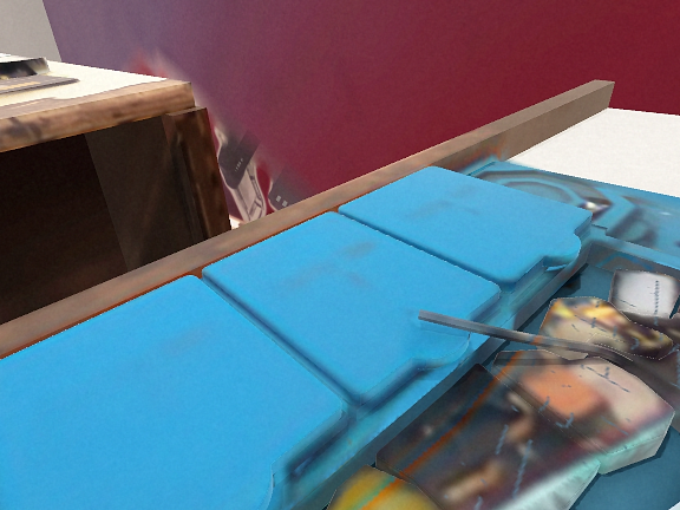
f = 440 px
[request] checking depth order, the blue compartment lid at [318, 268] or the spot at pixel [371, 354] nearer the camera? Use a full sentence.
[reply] Weighing the blue compartment lid at [318, 268] against the spot at pixel [371, 354] for camera distance, the nearer is the spot at pixel [371, 354].
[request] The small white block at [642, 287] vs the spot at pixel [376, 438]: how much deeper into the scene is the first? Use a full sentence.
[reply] Taking the spot at pixel [376, 438] as the reference, the small white block at [642, 287] is farther away by 3.4 centimetres.
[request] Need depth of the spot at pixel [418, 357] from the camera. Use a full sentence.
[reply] The camera is separated from the spot at pixel [418, 357] by 7.4 centimetres.
